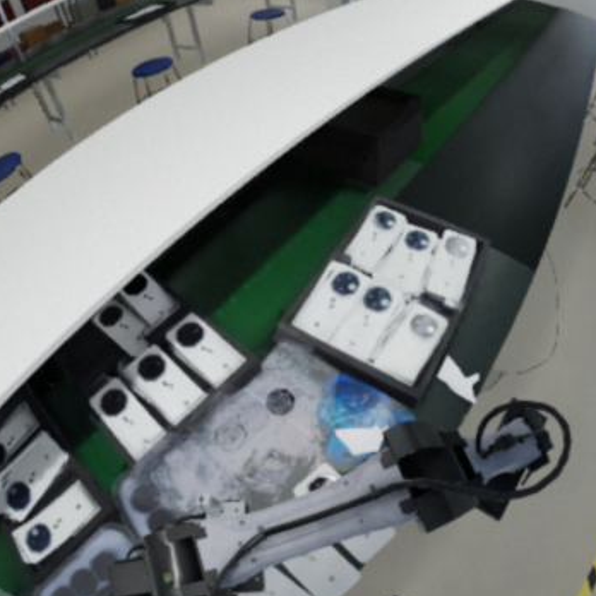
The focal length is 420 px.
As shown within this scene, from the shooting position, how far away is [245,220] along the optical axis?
3.467 feet

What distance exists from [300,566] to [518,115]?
4.981ft

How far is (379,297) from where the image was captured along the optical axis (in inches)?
31.11

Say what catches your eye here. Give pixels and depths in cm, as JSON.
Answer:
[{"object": "dark tray", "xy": [411, 391], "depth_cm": 67.8}, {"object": "phone back cover", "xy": [369, 257], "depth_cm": 87.8}]

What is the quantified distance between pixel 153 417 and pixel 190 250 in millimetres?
445

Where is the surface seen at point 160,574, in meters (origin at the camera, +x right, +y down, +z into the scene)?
(-0.114, 0.239, 0.292)

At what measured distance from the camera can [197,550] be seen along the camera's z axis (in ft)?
0.980

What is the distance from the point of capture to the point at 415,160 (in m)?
1.147

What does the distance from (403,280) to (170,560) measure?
2.248 feet

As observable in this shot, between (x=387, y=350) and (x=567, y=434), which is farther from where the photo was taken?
(x=387, y=350)

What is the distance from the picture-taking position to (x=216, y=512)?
0.486m

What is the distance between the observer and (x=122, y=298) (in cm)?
89.1

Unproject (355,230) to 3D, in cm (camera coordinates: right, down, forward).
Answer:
(12.7, -14.8, 90.9)

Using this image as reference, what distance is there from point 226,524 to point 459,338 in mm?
610

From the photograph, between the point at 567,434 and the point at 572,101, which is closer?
the point at 567,434

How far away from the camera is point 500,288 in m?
0.842

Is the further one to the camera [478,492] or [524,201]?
[524,201]

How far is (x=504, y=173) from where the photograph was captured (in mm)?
1077
